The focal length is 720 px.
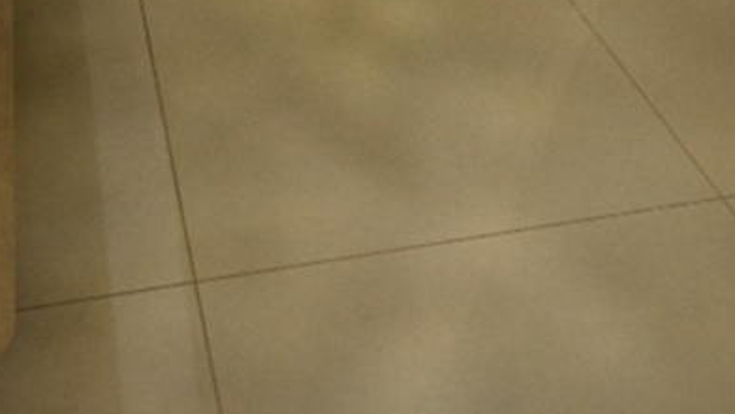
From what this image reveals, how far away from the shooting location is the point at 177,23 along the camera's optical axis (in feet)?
2.977

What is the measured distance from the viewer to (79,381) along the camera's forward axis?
1.897 feet

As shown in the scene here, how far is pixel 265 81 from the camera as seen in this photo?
33.70 inches

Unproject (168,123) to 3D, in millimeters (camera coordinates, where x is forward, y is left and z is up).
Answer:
(789, 214, 89)

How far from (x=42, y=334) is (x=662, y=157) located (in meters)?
0.698

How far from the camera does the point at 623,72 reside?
968 mm

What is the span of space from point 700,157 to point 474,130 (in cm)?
28.3

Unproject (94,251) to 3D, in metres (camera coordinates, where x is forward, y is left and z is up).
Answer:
(0.665, 0.248, -0.041)

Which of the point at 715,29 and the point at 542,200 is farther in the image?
the point at 715,29

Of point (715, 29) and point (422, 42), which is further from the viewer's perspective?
point (715, 29)

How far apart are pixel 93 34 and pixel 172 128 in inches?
7.29

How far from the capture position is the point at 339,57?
0.906 m

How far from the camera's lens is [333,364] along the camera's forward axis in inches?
24.27

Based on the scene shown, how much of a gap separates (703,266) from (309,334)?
0.429 metres

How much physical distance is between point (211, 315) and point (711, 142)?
2.131ft

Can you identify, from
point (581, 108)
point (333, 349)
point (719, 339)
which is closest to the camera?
point (333, 349)

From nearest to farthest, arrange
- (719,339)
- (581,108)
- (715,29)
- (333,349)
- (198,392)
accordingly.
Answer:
(198,392), (333,349), (719,339), (581,108), (715,29)

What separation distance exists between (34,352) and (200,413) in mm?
146

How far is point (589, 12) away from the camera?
105.7 cm

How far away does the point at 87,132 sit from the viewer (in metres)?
0.764

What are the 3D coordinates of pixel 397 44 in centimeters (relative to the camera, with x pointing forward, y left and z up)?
(94.1, -3.9, 20.8)

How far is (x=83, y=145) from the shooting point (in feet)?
2.463

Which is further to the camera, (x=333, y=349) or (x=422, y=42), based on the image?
(x=422, y=42)
